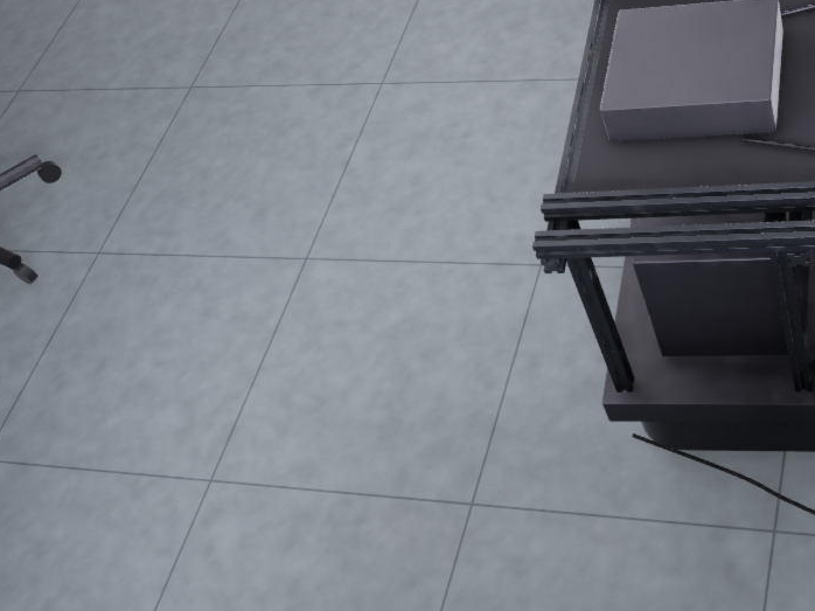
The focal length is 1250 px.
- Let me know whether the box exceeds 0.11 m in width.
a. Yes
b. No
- a
